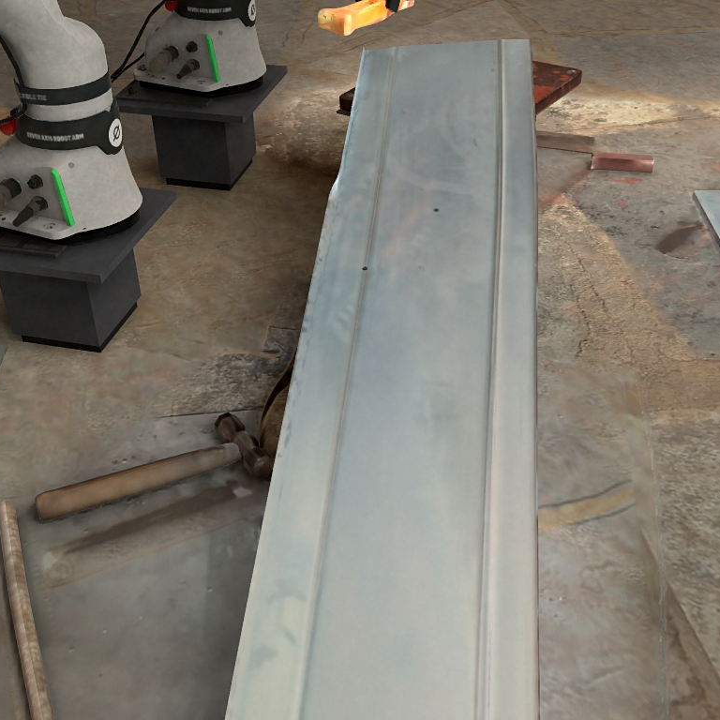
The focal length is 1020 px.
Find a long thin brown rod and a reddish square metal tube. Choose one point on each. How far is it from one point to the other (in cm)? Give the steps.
Long thin brown rod: at (10, 556), depth ≈ 107.3 cm
Reddish square metal tube: at (647, 162), depth ≈ 180.3 cm
Gap in the image plane ≈ 103.5 cm
Depth gap = 180.3 - 107.3 = 73.0 cm
Total distance = sqrt(gap in the image plane^2 + depth gap^2) = sqrt(103.5^2 + 73.0^2) = 126.7 cm
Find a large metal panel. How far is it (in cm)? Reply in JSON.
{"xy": [364, 480], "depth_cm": 97.4}
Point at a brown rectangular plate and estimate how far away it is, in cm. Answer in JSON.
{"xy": [556, 143], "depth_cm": 191.6}
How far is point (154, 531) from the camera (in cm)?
112.5
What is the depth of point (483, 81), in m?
1.375
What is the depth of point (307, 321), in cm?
110.6
